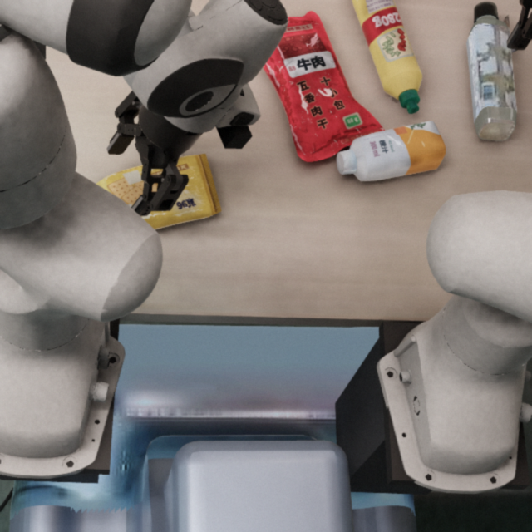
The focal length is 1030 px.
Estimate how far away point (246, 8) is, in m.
1.017
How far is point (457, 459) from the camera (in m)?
1.185
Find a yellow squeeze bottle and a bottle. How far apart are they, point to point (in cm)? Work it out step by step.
Yellow squeeze bottle: pixel (387, 53), depth ≈ 144.9 cm
Bottle: pixel (492, 60), depth ≈ 147.0 cm
Difference across the image ≈ 15.3 cm
Depth difference = 147.0 - 144.9 = 2.1 cm
Distance = √(difference across the image² + depth difference²) = √(15.3² + 2.1²) = 15.4 cm
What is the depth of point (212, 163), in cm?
138.5
